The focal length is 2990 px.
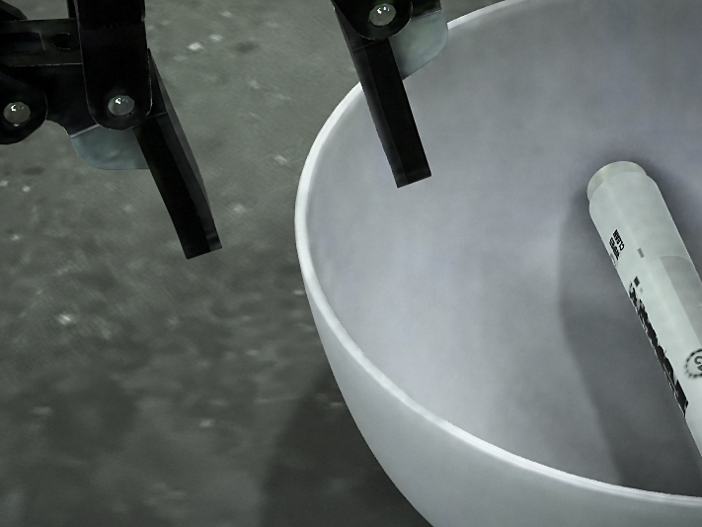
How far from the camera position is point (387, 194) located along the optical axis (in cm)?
66.1

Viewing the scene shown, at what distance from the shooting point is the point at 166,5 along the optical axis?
0.789 meters

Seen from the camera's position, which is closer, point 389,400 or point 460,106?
point 389,400

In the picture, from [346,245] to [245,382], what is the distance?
1.98 inches

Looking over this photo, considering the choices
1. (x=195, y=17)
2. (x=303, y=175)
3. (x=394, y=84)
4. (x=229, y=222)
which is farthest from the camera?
(x=195, y=17)

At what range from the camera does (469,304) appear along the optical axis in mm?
674

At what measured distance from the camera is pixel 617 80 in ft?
2.255

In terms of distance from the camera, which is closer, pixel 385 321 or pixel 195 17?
pixel 385 321

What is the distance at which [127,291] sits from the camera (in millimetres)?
700

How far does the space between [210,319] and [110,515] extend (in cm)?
6.7

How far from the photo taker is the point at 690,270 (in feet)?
2.142

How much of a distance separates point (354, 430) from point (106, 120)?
13.6cm

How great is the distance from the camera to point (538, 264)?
2.248ft

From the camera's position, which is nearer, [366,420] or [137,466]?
[366,420]

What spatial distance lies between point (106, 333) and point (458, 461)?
5.69 inches

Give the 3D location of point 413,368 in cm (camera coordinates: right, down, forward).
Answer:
(1.4, 2.3, 65.4)

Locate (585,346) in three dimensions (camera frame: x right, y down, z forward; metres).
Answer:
(0.053, 0.019, 0.673)

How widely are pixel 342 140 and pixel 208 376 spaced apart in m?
0.070

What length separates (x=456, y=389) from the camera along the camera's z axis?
2.157 feet

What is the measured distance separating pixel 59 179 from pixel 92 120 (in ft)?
0.575

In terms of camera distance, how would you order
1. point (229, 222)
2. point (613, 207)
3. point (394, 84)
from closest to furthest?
1. point (394, 84)
2. point (613, 207)
3. point (229, 222)

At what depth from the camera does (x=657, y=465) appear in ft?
2.109

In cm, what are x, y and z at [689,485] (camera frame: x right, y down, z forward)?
(7.2, 4.7, 63.8)
